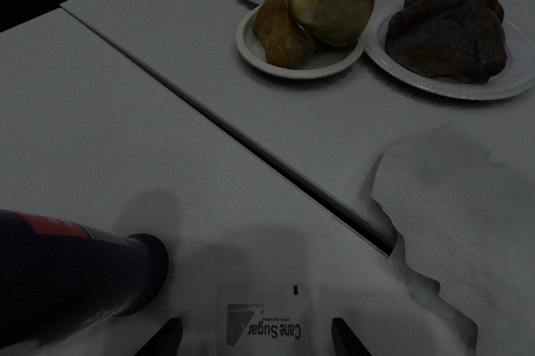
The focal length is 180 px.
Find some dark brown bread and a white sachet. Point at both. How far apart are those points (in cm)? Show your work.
Dark brown bread: at (465, 47), depth ≈ 16.9 cm
White sachet: at (269, 335), depth ≈ 10.5 cm
Gap in the image plane ≈ 28.3 cm
Depth gap = 16.9 − 10.5 = 6.4 cm
Straight-line distance = √(gap in the image plane² + depth gap²) = √(28.3² + 6.4²) = 29.0 cm
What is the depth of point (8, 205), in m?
0.144
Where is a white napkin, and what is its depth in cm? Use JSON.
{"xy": [481, 228], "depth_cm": 12.4}
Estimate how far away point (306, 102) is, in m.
0.182
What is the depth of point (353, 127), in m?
0.169
